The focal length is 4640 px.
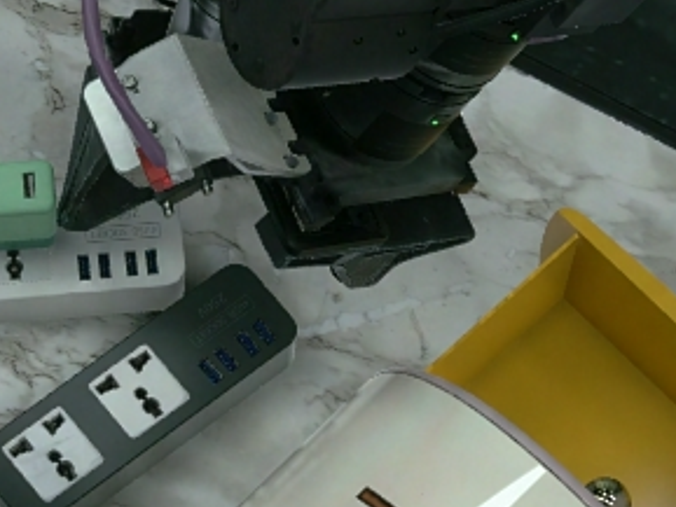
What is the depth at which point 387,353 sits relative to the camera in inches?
84.96

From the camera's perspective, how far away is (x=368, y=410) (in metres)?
1.92

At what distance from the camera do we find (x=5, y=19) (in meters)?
2.21

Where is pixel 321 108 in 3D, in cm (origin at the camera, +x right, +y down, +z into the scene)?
(-0.6, -5.7, 181.8)

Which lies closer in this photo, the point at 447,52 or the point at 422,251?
the point at 447,52

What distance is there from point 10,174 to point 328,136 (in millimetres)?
313

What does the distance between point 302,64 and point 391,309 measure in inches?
18.46

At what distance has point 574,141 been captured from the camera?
7.233ft

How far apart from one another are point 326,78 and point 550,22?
0.09 m

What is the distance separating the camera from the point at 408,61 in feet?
5.72

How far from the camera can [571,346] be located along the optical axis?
6.759 ft

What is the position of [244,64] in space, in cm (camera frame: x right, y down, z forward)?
(-3.5, -7.1, 173.6)

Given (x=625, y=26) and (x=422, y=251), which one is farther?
(x=625, y=26)

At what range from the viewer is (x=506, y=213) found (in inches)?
86.15

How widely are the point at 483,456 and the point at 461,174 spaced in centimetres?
11.7

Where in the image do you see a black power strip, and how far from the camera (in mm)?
[83,461], 2096 mm

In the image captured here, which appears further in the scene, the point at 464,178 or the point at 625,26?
the point at 625,26

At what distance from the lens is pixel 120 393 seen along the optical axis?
211.0 cm
